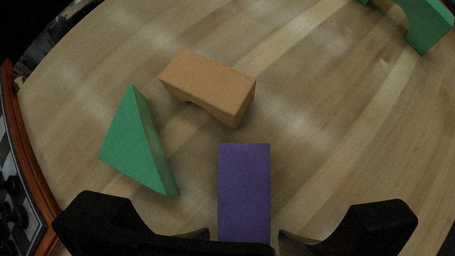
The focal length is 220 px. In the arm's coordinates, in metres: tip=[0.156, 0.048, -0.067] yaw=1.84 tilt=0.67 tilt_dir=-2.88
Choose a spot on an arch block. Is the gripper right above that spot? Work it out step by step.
Arch block: at (219, 92)
Where the gripper would land: (244, 227)
Error right in the picture ≈ -0.022 m
Error up in the picture ≈ 0.108 m
Picture right, in the arm's axes = (cos(yaw), sin(yaw)) = (cos(1.84), sin(1.84)) = (-0.266, 0.964)
Picture up, in the arm's axes = (-sin(yaw), cos(yaw)) = (-0.964, -0.266)
Move = error right * picture right + error up * picture up = -0.022 * (-0.266, 0.964) + 0.108 * (-0.964, -0.266) = (-0.098, -0.050) m
New position = tip + move = (0.156, 0.048) + (-0.098, -0.050) = (0.058, -0.002) m
Distance to move = sqrt((-0.098)^2 + (-0.050)^2) = 0.110 m
Lined up (within 0.02 m)? 0.110 >= 0.02, so no
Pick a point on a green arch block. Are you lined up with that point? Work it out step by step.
Green arch block: at (421, 31)
Where the gripper would land: (244, 227)
Error right in the picture ≈ 0.231 m
Error up in the picture ≈ 0.221 m
Picture right, in the arm's axes = (cos(yaw), sin(yaw)) = (cos(1.84), sin(1.84)) = (-0.266, 0.964)
Picture up, in the arm's axes = (-sin(yaw), cos(yaw)) = (-0.964, -0.266)
Move = error right * picture right + error up * picture up = 0.231 * (-0.266, 0.964) + 0.221 * (-0.964, -0.266) = (-0.274, 0.164) m
New position = tip + move = (0.156, 0.048) + (-0.274, 0.164) = (-0.118, 0.212) m
Distance to move = sqrt((-0.274)^2 + 0.164^2) = 0.319 m
Lined up (within 0.02 m)? 0.319 >= 0.02, so no
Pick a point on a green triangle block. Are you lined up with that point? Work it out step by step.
Green triangle block: at (142, 160)
Where the gripper would land: (244, 227)
Error right in the picture ≈ -0.080 m
Error up in the picture ≈ 0.051 m
Picture right, in the arm's axes = (cos(yaw), sin(yaw)) = (cos(1.84), sin(1.84)) = (-0.266, 0.964)
Picture up, in the arm's axes = (-sin(yaw), cos(yaw)) = (-0.964, -0.266)
Move = error right * picture right + error up * picture up = -0.080 * (-0.266, 0.964) + 0.051 * (-0.964, -0.266) = (-0.028, -0.091) m
New position = tip + move = (0.156, 0.048) + (-0.028, -0.091) = (0.128, -0.043) m
Distance to move = sqrt((-0.028)^2 + (-0.091)^2) = 0.095 m
Lined up (within 0.02 m)? 0.095 >= 0.02, so no
